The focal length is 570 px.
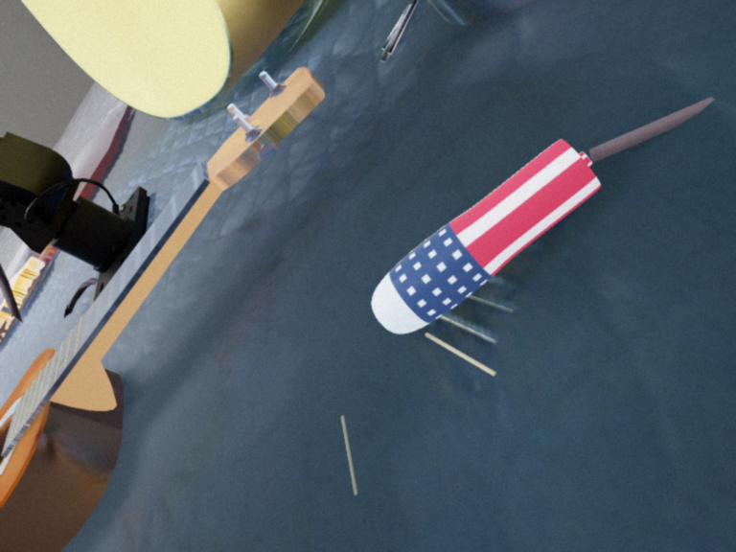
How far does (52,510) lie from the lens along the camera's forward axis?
0.386m

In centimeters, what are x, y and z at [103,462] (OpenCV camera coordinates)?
(-18.8, 13.3, 40.4)

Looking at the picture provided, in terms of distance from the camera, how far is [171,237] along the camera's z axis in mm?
375

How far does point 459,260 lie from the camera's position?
0.215 meters

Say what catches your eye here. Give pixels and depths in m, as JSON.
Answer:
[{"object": "small orange guitar", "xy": [72, 474], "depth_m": 0.389}, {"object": "flag handled screwdriver", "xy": [454, 260], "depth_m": 0.215}]

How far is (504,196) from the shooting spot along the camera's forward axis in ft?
0.695

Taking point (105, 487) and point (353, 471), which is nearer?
point (353, 471)

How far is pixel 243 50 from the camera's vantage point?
56.6cm

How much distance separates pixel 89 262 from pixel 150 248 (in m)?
0.291

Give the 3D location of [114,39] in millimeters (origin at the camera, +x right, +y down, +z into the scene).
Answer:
(-295, -275, 661)

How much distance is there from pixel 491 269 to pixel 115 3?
1.860 ft

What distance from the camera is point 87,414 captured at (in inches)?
16.44

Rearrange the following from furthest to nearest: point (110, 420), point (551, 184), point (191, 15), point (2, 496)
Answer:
point (191, 15), point (110, 420), point (2, 496), point (551, 184)

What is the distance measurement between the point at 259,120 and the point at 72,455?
262 millimetres

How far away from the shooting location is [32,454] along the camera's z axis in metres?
0.374

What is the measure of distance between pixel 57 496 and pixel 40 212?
296 mm

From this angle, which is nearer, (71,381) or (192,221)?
(192,221)

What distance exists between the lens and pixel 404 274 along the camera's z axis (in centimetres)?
22.3
